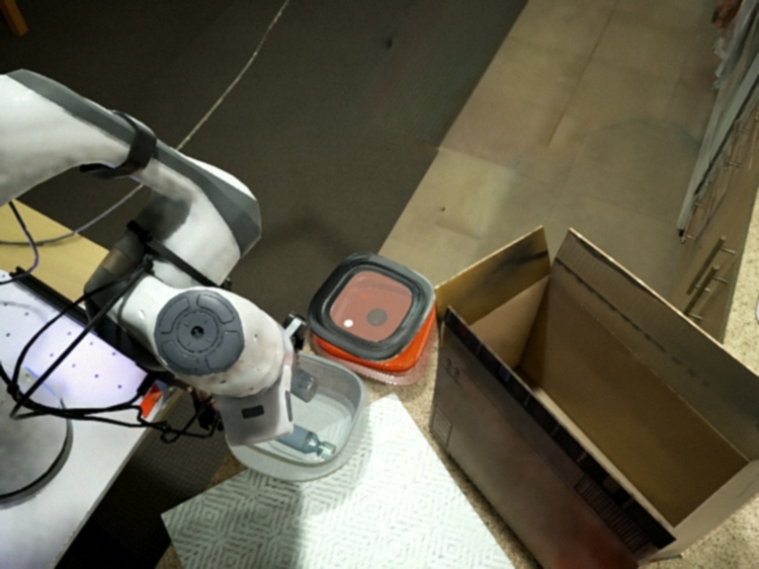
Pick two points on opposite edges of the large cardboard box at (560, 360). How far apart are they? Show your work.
Actual size ≈ 35.3 cm
Endpoints: (478, 260), (706, 539)
Size in pixels = sqrt((706 - 478)^2 + (539 - 260)^2) = 360 px
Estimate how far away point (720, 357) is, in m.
0.73
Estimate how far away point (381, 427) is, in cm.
101.0
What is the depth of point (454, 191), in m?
2.44
